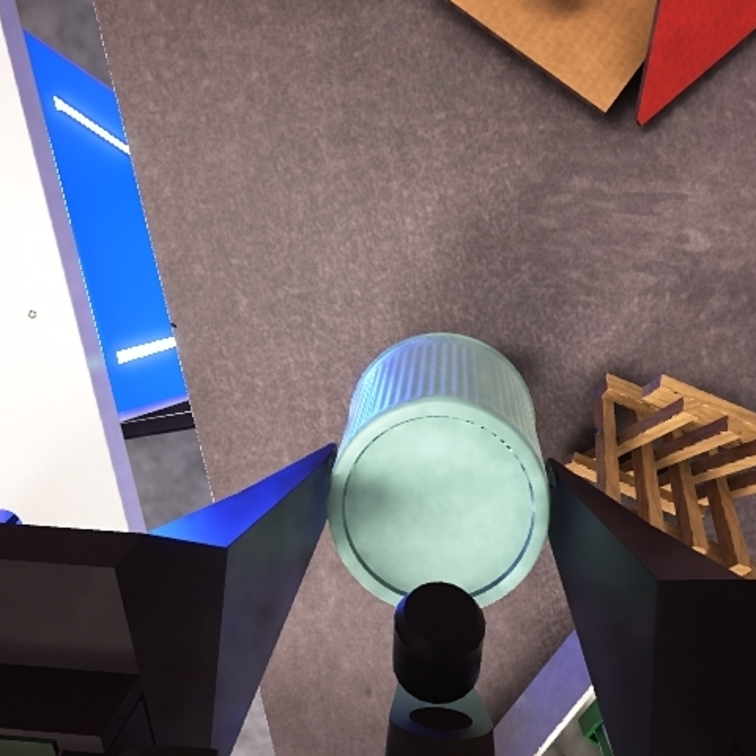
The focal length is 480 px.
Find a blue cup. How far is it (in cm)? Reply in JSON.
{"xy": [440, 504], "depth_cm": 11.7}
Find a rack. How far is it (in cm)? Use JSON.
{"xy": [662, 402], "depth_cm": 20.8}
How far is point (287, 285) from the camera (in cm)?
27.3
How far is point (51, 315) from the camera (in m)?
0.281
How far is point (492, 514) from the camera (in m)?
0.117
